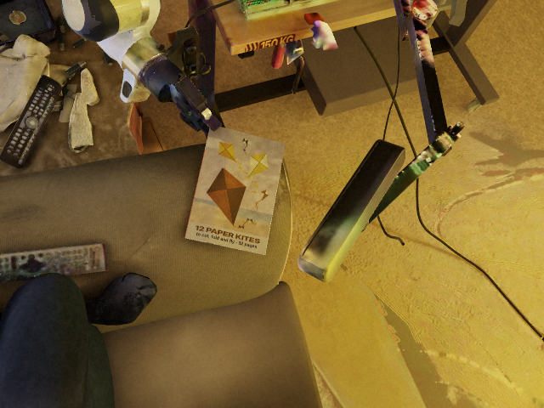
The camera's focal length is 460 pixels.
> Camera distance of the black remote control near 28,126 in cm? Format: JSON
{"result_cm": 97.5}
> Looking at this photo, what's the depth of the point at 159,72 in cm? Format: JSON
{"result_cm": 88.0}
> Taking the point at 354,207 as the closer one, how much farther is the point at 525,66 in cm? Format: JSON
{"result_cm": 157.8}
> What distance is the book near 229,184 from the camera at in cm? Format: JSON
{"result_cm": 87.7}
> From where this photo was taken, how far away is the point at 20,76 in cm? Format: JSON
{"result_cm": 97.8}
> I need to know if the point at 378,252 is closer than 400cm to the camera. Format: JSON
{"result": true}
